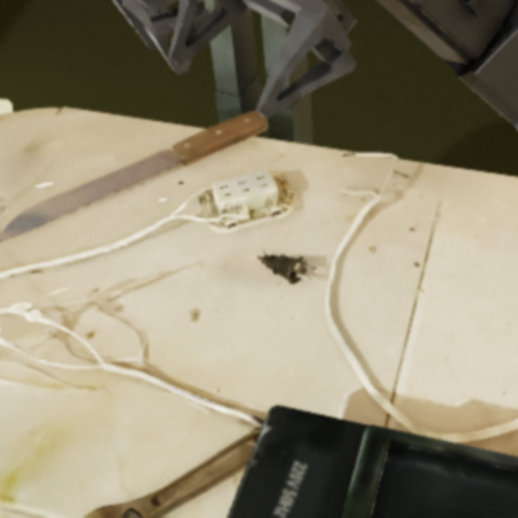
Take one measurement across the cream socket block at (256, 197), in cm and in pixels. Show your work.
True span ≈ 10.0 cm
Endpoints: (203, 212), (290, 188)
Apparent span = √((290 − 203)² + (212 − 188)²) = 90 px
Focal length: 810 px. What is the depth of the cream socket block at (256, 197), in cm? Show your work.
Distance = focal length × true span ÷ apparent span = 810 × 10.0 ÷ 90 = 90.0 cm
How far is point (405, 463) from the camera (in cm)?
60.1
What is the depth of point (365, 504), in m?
0.56
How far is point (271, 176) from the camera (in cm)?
88.1
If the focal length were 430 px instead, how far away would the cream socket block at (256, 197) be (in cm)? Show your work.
Distance = focal length × true span ÷ apparent span = 430 × 10.0 ÷ 90 = 47.8 cm
